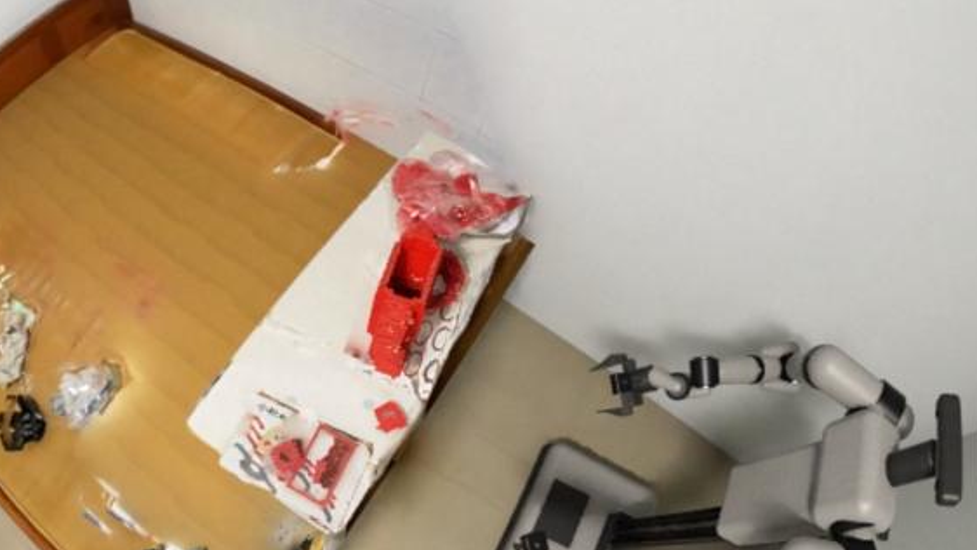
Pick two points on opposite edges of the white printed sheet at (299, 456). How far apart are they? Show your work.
Actual size ≈ 29.2 cm
Endpoints: (240, 421), (363, 494)
Size in the image = sqrt((363 - 240)^2 + (494 - 421)^2) = 143 px
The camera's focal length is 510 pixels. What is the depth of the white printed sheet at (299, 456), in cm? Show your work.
Distance = focal length * actual size / size in the image = 510 * 29.2 / 143 = 104.1 cm
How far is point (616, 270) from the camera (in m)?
1.58
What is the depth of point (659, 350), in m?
1.76
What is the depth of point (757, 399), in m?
1.64
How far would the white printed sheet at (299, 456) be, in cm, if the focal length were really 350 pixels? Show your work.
Distance = focal length * actual size / size in the image = 350 * 29.2 / 143 = 71.5 cm
